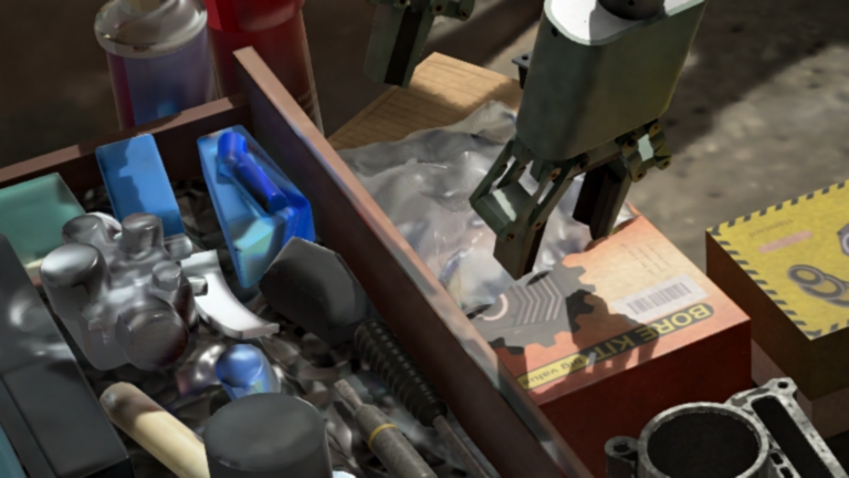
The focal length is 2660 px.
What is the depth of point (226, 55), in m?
1.724
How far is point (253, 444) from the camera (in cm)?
130.8
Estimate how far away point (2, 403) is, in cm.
144.6
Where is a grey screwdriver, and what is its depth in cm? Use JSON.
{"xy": [391, 450], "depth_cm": 143.5}
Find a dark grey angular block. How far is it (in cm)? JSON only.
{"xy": [327, 280], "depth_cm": 153.2}
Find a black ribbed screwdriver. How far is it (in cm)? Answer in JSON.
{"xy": [386, 345], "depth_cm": 150.1}
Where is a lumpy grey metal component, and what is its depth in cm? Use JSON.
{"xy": [119, 303], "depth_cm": 148.8}
